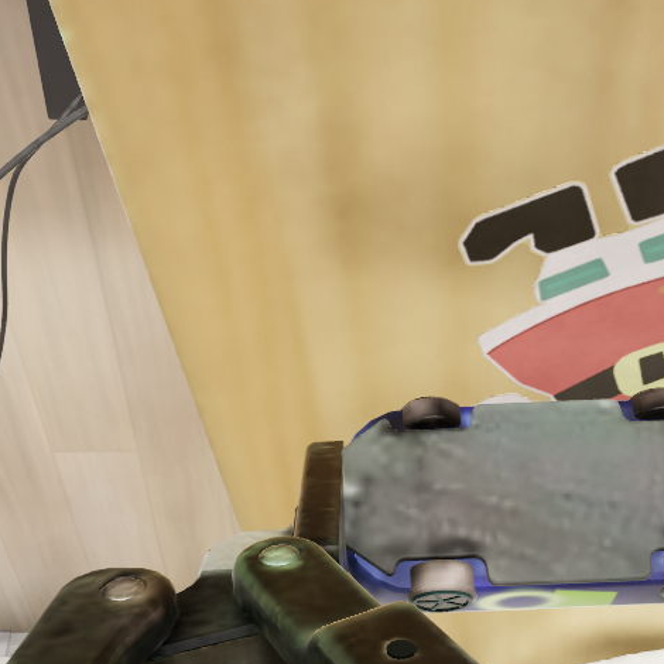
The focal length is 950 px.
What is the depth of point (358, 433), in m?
0.155
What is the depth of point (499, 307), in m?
0.178
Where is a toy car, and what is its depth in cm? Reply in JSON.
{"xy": [428, 533], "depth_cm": 14.5}
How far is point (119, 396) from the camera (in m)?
1.615
